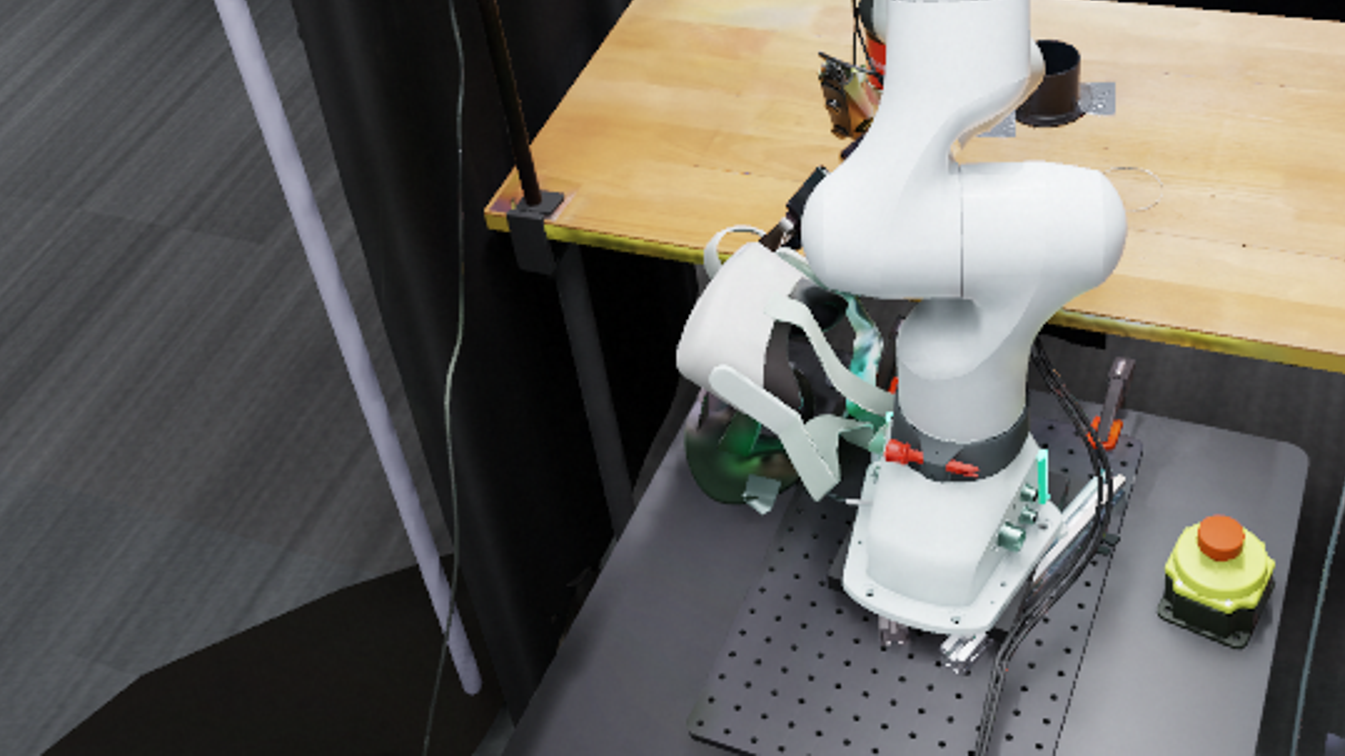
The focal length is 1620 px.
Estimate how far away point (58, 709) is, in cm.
262.4
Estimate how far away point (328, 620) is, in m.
2.667
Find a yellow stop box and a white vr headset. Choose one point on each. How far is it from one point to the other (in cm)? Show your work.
Yellow stop box: pixel (1206, 585), depth ~ 140.9 cm
White vr headset: pixel (744, 375), depth ~ 151.3 cm
Gap in the image plane ~ 42.8 cm
Depth gap = 151.3 - 140.9 = 10.4 cm
Total distance = sqrt(gap in the image plane**2 + depth gap**2) = sqrt(42.8**2 + 10.4**2) = 44.0 cm
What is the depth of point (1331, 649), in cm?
235.5
